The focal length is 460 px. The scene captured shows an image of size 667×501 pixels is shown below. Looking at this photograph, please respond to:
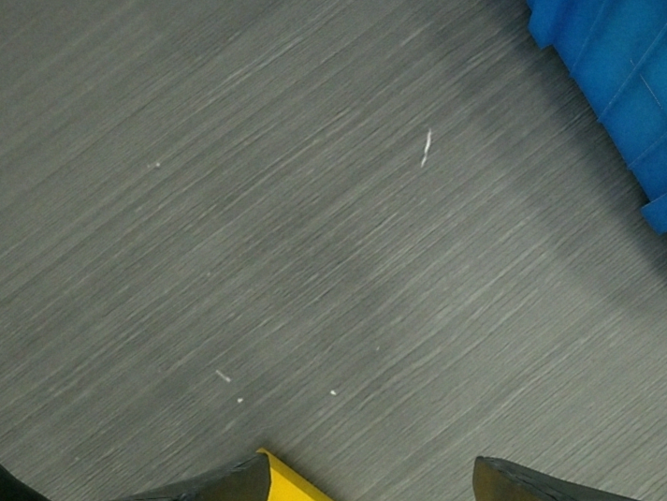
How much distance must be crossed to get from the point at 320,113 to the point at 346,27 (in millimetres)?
63

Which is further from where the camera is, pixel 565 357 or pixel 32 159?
pixel 32 159

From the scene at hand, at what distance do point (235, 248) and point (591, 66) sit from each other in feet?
0.781

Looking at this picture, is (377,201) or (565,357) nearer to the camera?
(565,357)

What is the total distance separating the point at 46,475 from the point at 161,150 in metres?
0.210

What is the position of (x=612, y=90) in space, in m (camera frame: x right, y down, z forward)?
(0.156, -0.090, 0.241)

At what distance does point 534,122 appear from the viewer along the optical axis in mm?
274

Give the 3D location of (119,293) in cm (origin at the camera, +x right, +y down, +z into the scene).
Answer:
(-13.3, 2.7, 30.3)

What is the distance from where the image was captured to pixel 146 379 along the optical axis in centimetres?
28.9

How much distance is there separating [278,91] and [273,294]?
13.4cm

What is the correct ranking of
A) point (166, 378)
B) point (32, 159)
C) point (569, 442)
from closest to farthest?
point (569, 442) → point (166, 378) → point (32, 159)

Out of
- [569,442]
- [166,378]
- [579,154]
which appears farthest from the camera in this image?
[166,378]

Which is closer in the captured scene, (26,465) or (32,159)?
(26,465)

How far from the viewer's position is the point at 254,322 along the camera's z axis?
0.283m

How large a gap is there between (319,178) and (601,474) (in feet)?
0.773

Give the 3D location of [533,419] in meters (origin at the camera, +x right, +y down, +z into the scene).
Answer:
(0.112, 0.095, 0.242)

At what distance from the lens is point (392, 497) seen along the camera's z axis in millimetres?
249

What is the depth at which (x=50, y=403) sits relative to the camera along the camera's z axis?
297 mm

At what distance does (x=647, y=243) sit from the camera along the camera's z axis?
0.248 meters

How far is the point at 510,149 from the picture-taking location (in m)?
0.274

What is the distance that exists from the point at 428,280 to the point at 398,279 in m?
0.018

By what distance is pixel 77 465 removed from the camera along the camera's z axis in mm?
287

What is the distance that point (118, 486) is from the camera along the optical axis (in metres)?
0.280
